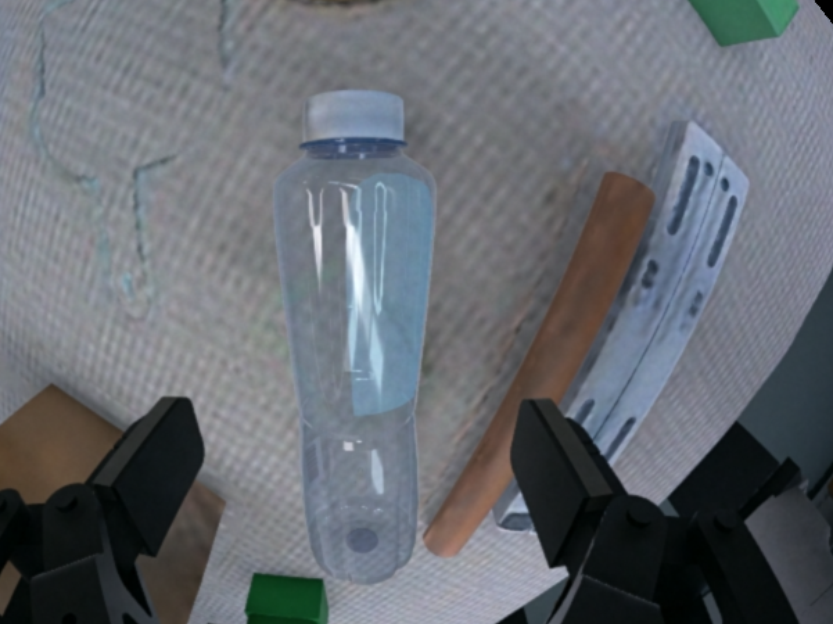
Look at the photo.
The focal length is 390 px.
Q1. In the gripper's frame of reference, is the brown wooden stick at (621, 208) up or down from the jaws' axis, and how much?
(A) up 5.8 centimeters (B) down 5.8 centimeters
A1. A

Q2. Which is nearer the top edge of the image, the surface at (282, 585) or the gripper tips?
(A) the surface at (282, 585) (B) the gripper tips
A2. B

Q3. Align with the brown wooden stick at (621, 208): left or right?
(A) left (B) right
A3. B

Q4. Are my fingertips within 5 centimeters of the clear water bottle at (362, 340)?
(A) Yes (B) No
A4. A

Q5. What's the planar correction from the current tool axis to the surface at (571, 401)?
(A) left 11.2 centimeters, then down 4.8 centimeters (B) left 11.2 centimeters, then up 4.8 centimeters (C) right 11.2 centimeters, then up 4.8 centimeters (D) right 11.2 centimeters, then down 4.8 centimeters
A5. D

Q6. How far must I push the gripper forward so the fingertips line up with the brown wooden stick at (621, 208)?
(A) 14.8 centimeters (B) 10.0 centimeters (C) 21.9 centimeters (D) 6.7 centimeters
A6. D

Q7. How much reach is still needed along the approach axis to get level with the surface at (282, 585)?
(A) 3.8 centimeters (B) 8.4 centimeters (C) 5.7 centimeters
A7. B

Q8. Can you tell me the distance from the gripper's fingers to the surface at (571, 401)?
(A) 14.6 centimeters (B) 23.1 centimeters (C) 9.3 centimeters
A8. A

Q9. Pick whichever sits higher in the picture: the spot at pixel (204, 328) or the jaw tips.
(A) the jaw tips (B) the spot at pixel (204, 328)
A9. B

